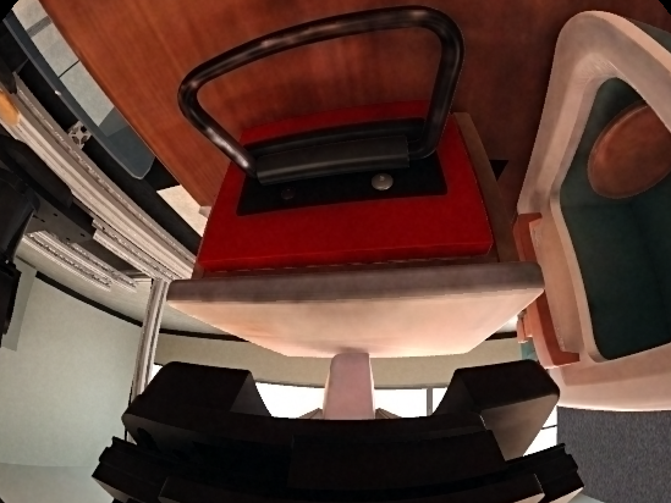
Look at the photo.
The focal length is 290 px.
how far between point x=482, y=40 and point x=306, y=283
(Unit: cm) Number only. 12.9
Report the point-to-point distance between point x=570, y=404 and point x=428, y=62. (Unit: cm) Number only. 18.3
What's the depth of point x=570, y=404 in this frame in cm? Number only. 9.6
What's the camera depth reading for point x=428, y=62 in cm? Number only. 10.8
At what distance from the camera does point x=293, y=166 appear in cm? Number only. 10.9
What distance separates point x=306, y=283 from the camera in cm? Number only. 9.3
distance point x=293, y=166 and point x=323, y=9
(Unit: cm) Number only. 7.1
